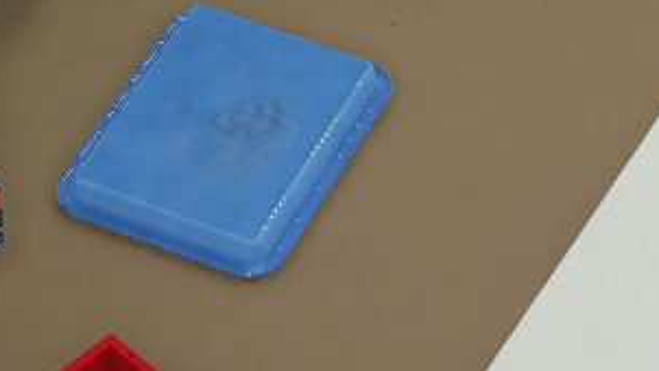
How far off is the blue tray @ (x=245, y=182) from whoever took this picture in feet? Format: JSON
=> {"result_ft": 14.3}
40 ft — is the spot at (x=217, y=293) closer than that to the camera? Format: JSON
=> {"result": true}
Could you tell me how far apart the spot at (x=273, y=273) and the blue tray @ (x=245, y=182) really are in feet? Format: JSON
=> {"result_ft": 0.4}
